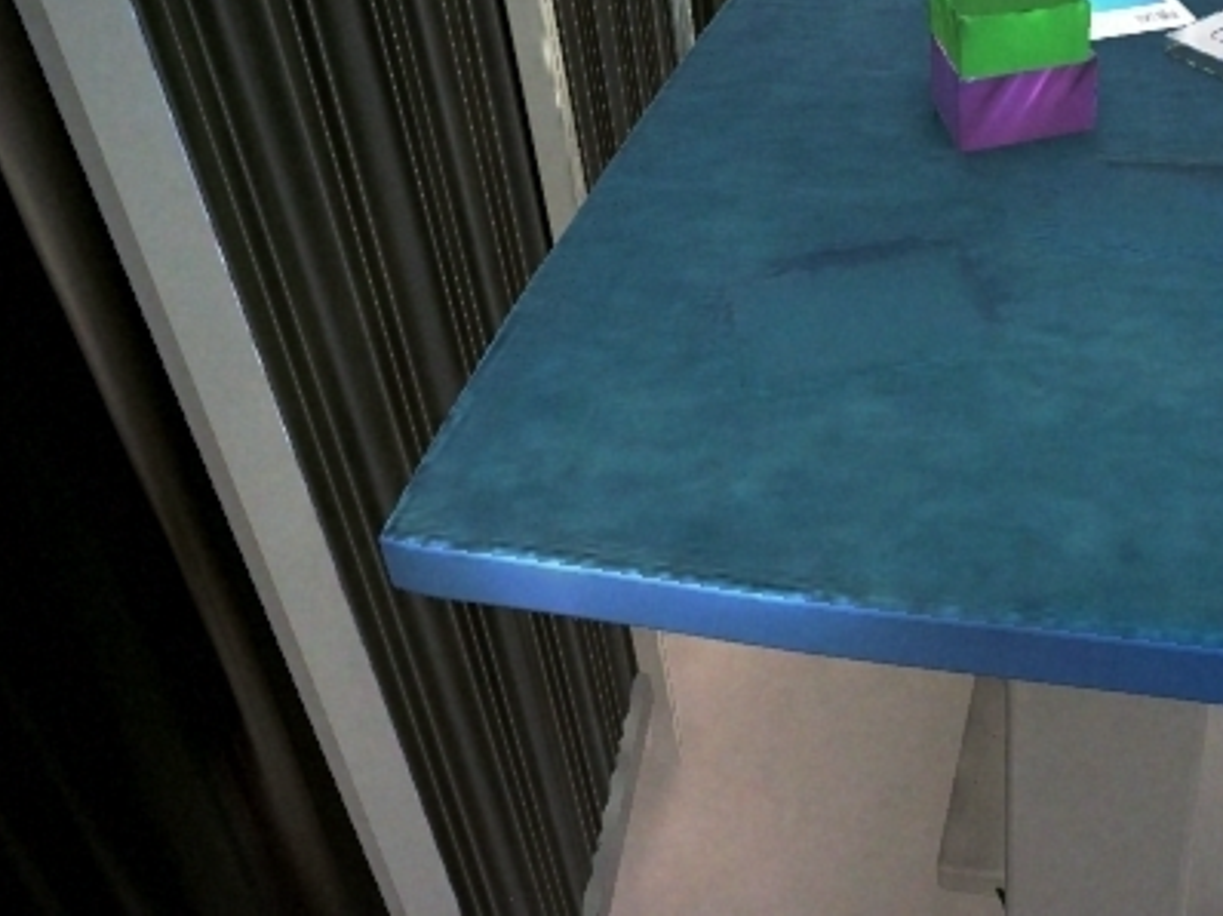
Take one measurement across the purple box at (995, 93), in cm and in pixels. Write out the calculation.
Actual span ≈ 8.2 cm
Edge pixels: (931, 93), (1096, 93)
Span in the image = 1096 - 931 = 165 px
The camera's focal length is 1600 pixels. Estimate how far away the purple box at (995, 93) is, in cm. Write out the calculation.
Depth = focal length · actual span / span in the image = 1600 · 8.2 / 165 = 79.5 cm
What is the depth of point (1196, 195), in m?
0.718
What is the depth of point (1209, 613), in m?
0.511
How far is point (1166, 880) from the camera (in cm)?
69.1
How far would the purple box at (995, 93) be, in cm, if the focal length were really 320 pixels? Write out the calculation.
Depth = focal length · actual span / span in the image = 320 · 8.2 / 165 = 15.9 cm
